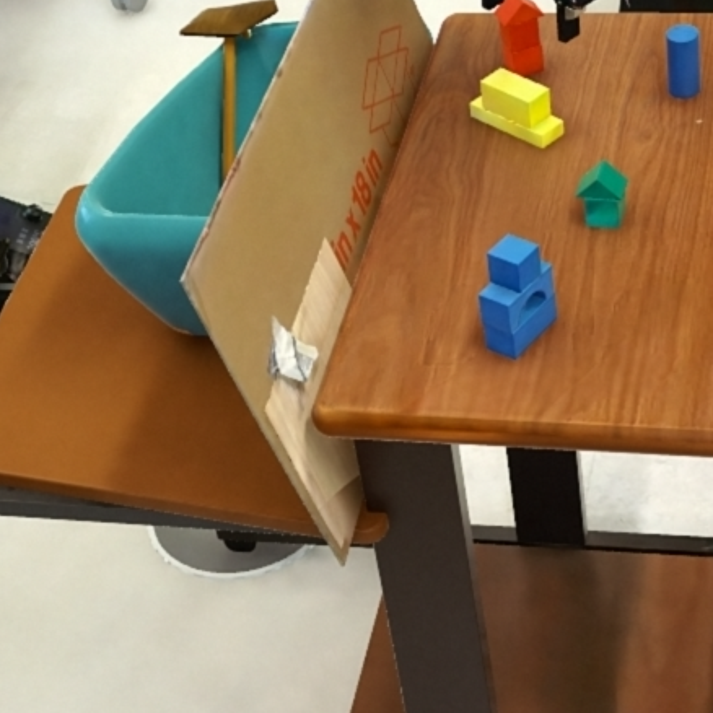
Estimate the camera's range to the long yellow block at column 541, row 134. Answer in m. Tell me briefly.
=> Maybe 1.83 meters.
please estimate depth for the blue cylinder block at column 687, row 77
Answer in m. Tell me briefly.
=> It's about 1.86 meters away.
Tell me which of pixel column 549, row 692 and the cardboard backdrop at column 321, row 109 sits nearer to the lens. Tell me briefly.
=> Looks like the cardboard backdrop at column 321, row 109.
